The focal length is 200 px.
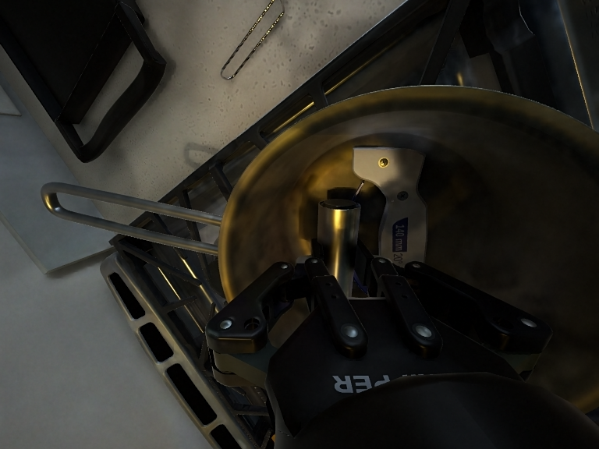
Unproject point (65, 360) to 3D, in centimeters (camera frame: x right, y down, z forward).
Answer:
(-35.0, 20.3, 30.2)

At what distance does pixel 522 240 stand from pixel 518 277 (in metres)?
0.02

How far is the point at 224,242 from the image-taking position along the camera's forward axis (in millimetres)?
110

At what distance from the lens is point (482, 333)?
8.2cm

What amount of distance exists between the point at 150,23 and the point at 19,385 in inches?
19.11

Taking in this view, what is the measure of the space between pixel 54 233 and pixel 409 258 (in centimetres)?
51.2

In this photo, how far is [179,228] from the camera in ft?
1.22

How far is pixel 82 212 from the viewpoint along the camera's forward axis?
1.199ft

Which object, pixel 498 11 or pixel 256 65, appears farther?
pixel 256 65

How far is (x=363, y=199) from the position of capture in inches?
6.86

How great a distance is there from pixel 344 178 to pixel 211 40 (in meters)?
0.21

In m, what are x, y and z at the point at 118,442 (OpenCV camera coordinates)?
(-0.281, 0.340, 0.315)

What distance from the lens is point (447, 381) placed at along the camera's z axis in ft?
0.12

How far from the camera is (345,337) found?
6.8 cm

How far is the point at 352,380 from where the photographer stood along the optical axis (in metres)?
0.06

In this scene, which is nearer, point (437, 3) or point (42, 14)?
point (437, 3)

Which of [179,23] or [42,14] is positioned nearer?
[179,23]
